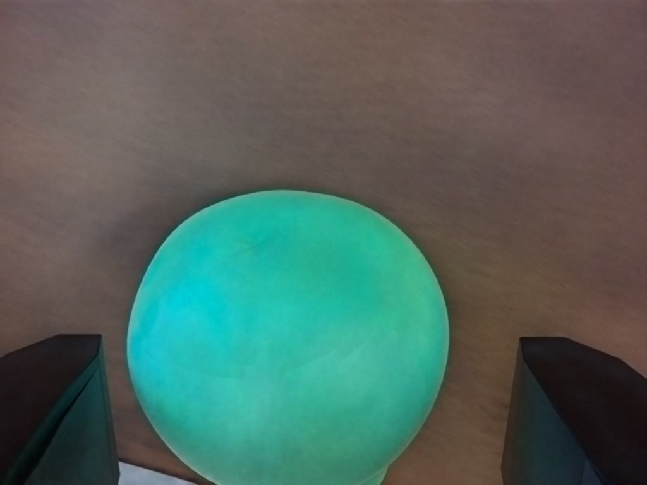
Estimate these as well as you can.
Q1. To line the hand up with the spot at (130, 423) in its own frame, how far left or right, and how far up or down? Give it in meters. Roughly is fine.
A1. Go 0.03 m to the left and 0.02 m down.

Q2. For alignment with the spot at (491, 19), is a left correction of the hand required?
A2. Nope

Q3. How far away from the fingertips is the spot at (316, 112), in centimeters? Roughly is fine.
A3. About 4 cm from the spot at (316, 112).

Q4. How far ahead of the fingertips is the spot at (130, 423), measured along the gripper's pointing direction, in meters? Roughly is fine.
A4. 0.02 m or so.

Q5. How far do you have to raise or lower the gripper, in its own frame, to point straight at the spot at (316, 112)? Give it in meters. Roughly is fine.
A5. It's 0.04 m up.

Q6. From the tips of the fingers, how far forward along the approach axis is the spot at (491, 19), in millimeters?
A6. Roughly 24 mm ahead of the tips.

